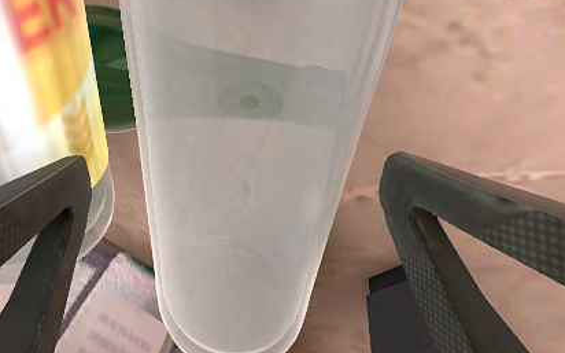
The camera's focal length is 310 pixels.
Let me check the distance from the point at (428, 191) to the point at (170, 339). Give it in millimeters. 298
distance camera the point at (41, 301)
Give it in millimeters. 57
How distant is the point at (451, 180) from the point at (29, 50) (millimeters)? 106
Give the depth of the point at (428, 191) relative to the camera. Give it in millimeters. 83
From where this photo was taken, how far away is the point at (29, 50) (millimeters)? 63
The point at (100, 345) is how far from the camera (millimeters)? 253
From the viewpoint of this shot, is the point at (170, 339) under 400mm away? Write 1 for yes and 0 for no. 1
The point at (451, 180) or the point at (45, 305), which one's closer? point at (45, 305)
